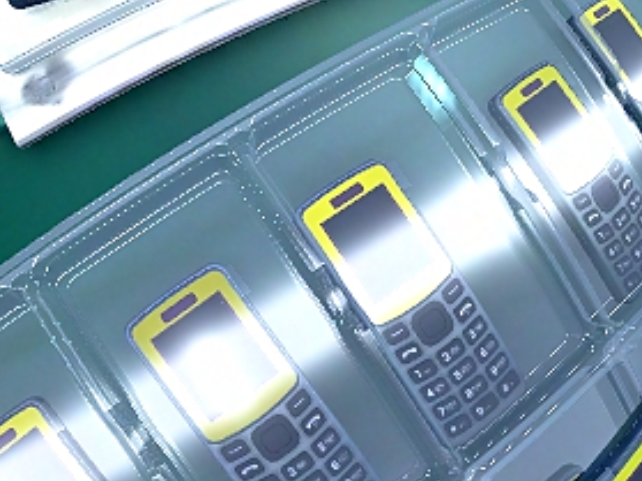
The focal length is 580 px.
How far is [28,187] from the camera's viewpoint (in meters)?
0.226

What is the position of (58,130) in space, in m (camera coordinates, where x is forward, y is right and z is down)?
(0.232, -0.113, -0.050)

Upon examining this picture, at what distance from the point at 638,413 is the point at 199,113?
0.671 feet

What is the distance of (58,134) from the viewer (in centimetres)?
23.2

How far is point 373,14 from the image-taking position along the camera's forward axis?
0.887 feet

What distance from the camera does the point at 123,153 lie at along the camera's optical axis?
0.236 metres

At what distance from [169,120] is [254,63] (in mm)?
47

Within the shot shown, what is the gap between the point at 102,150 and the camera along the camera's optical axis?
0.769 feet

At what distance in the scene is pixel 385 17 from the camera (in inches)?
10.69

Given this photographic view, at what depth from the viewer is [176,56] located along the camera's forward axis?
0.771ft

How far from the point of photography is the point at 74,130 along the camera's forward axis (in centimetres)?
23.4

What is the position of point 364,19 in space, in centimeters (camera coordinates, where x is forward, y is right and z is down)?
(26.9, 2.3, -10.8)

